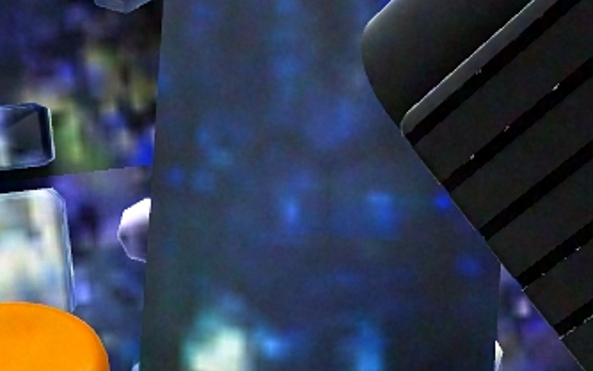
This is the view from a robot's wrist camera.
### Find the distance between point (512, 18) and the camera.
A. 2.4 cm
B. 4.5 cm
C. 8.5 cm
C

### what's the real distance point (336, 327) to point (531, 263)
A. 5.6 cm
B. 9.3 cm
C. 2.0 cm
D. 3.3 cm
D

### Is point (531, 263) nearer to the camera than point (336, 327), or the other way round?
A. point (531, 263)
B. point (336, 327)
A

